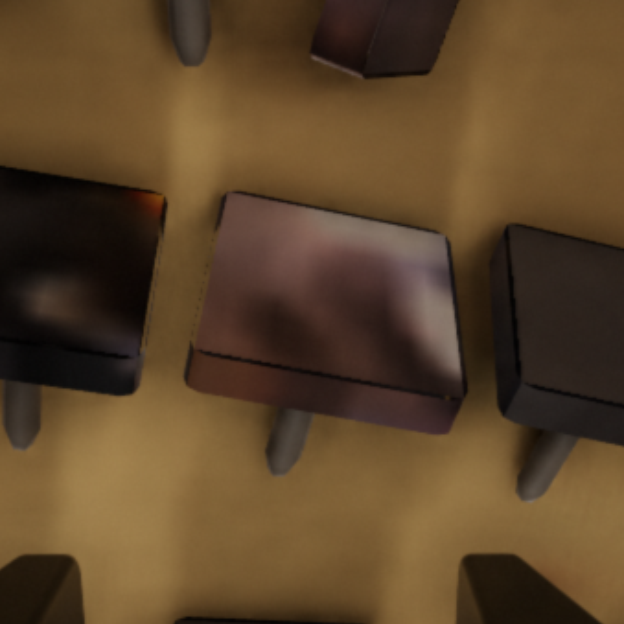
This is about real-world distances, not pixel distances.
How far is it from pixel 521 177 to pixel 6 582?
4.8 centimetres

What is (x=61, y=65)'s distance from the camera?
82 millimetres

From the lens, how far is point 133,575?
96 mm

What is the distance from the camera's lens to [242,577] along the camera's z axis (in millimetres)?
97

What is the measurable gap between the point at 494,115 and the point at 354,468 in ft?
0.102

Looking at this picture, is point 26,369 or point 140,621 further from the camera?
point 140,621

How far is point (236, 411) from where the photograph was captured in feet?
0.300

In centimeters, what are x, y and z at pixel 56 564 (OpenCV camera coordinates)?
(-1.8, 1.8, 7.8)

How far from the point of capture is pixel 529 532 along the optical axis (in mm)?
96

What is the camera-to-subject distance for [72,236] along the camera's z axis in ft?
0.259

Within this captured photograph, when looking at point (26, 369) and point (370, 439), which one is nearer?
point (26, 369)

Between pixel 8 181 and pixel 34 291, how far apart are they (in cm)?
1.2

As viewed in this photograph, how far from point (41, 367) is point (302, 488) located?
1.18 inches

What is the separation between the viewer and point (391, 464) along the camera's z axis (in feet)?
0.307

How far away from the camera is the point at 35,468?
9.2 cm

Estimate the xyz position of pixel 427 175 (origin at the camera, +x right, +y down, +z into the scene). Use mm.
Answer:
(9, -10, 86)

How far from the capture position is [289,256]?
0.080 m

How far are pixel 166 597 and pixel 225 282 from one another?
34mm

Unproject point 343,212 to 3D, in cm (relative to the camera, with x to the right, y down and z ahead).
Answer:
(0.2, -0.8, 8.6)

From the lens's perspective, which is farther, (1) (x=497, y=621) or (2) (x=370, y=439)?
(2) (x=370, y=439)

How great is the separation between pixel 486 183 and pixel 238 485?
32 mm
